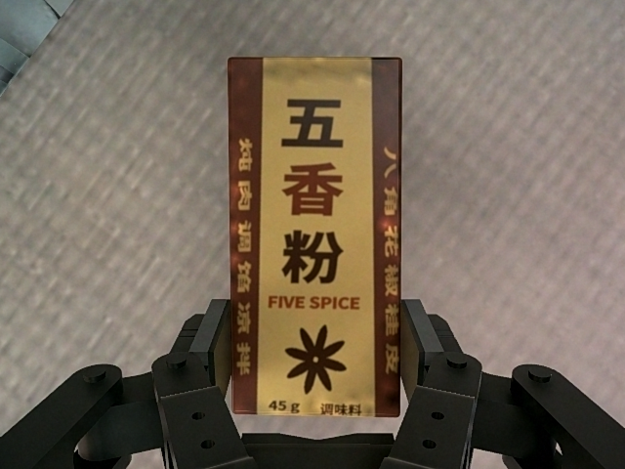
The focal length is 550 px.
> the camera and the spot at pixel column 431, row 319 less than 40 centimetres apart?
yes
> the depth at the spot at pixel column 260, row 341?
~17.0 centimetres
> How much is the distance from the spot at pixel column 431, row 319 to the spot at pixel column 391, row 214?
~3.5 centimetres
